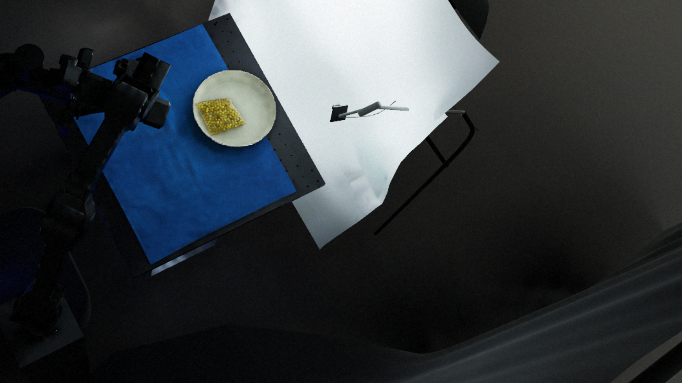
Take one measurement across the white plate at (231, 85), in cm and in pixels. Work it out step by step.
True span: about 19.8 cm
Opposite edges: (192, 108), (275, 108)
Span in pixels = 275 - 192 = 83 px
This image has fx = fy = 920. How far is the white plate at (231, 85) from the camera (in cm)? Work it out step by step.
Distance = focal length * true span / span in pixels = 920 * 19.8 / 83 = 219.5 cm
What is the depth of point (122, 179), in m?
2.100
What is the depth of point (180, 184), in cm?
212.9
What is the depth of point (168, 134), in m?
2.161
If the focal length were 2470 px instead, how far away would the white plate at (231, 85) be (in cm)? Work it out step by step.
Distance = focal length * true span / span in pixels = 2470 * 19.8 / 83 = 589.2 cm
